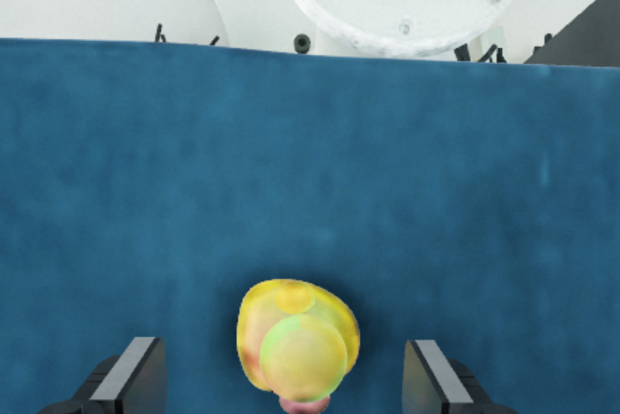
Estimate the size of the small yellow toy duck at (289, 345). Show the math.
Real size ≈ 3.4 cm
Edge pixels: (262, 389), (325, 290)
Size in pixels = √((325 − 262)² + (389 − 290)²) = 117 px
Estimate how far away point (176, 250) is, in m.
0.184
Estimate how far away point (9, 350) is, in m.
0.183
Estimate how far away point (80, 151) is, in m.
0.183
